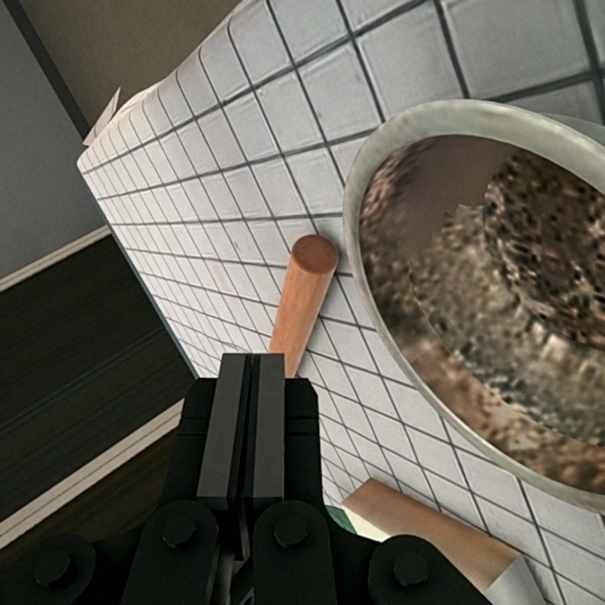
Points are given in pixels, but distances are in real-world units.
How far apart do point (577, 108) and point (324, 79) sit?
0.395 ft

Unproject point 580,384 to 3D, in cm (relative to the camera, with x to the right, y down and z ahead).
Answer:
(9.7, 2.9, 20.4)

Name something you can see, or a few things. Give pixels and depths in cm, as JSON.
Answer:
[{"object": "wooden stick", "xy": [296, 294], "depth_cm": 34.6}, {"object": "bowl", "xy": [388, 165], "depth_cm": 17.9}]

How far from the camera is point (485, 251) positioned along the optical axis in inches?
8.67

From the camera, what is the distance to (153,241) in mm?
677

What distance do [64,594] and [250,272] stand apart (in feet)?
1.282

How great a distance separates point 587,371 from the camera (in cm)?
20.3

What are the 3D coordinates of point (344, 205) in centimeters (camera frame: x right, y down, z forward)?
(1.4, -3.3, 19.9)

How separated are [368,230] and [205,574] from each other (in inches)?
5.52

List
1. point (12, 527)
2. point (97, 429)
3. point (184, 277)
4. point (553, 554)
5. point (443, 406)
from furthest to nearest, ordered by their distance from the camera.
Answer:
point (97, 429) → point (12, 527) → point (184, 277) → point (553, 554) → point (443, 406)

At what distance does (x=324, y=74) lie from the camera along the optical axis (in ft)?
0.844

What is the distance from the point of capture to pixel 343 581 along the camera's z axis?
91 mm

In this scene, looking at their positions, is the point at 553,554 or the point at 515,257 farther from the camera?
the point at 553,554

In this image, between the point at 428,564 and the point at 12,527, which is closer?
the point at 428,564

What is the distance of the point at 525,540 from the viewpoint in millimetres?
339

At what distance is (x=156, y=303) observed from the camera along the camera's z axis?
0.876m

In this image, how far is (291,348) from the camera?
419mm

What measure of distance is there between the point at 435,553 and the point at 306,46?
0.226 m
